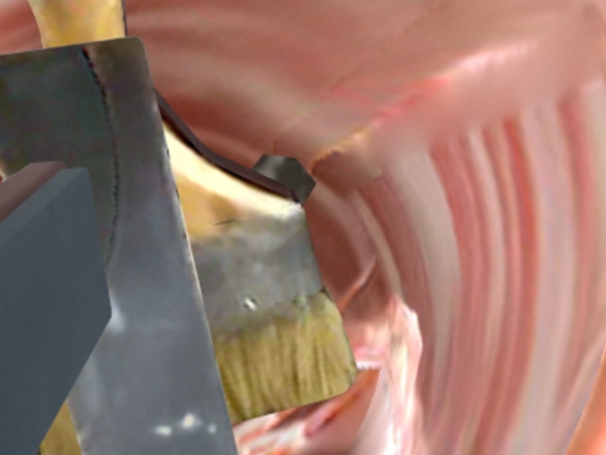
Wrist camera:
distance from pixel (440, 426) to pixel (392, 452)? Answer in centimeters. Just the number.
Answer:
3.2
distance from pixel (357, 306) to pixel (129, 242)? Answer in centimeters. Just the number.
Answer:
9.2
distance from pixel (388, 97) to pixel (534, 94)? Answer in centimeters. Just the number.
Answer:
8.0
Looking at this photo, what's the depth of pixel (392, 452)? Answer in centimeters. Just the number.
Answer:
23.1
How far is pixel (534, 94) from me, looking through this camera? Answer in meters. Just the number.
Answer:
0.189
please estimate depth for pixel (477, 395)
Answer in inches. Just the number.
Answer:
7.4
